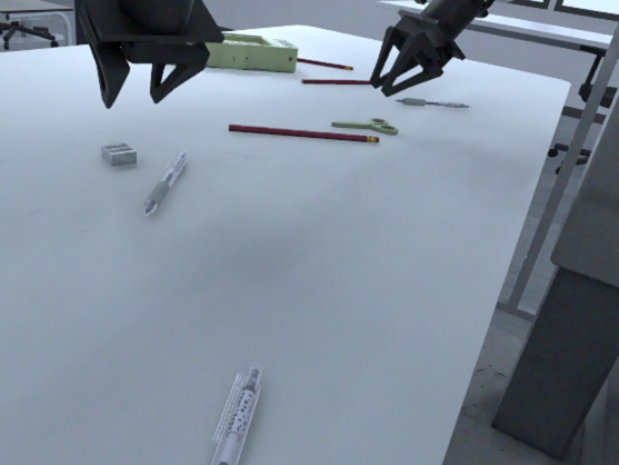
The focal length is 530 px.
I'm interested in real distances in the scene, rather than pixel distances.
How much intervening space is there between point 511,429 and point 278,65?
0.78m

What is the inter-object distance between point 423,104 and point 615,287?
0.40m

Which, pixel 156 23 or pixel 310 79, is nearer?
pixel 156 23

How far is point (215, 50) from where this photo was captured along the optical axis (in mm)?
916

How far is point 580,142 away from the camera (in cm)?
146.9

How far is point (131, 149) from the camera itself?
1.662ft

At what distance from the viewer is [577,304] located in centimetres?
82.1

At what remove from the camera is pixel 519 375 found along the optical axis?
91.0 cm

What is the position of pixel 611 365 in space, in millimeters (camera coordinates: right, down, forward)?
(464, 204, 835)

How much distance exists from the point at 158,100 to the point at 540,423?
32.20 inches

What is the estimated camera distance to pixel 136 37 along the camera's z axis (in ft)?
1.28

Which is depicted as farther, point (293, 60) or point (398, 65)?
point (293, 60)

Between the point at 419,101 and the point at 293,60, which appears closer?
the point at 419,101

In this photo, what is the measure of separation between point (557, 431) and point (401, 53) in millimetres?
676

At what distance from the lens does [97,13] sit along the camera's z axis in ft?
1.26

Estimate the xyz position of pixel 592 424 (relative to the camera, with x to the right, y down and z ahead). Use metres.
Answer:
(0.497, 0.336, 0.956)

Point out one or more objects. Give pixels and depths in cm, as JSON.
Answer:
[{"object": "green scissors", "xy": [385, 129], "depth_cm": 71.9}, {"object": "pen", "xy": [452, 106], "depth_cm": 91.1}]

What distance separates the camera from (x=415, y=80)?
700mm
